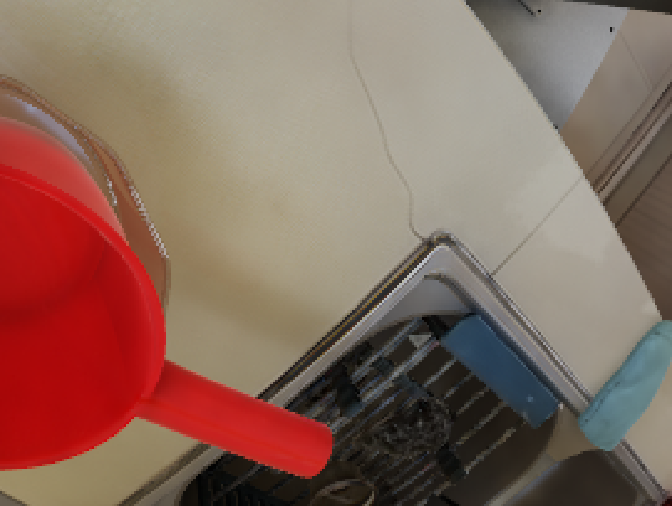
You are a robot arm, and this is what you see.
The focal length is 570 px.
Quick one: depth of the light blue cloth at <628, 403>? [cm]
54.0 cm

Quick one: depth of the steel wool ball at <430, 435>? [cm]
56.6 cm

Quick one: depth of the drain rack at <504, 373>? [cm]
48.0 cm

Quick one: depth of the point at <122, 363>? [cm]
26.0 cm

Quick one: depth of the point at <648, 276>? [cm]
127.1 cm

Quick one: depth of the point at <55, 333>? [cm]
29.7 cm

